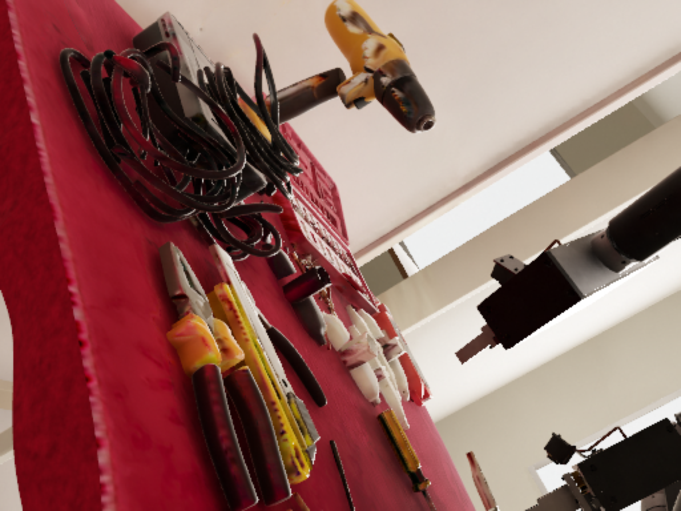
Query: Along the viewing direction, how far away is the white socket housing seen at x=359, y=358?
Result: ~21.9 inches
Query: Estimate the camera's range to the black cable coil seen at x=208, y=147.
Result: ~14.8 inches
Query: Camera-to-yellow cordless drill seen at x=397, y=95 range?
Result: ~21.7 inches
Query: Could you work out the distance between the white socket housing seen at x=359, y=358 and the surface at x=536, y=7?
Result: ~26.2 inches
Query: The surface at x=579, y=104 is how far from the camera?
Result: ~46.7 inches
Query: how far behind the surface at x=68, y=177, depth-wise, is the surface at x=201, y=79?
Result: ~5.1 inches
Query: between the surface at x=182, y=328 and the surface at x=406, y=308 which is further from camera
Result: the surface at x=406, y=308
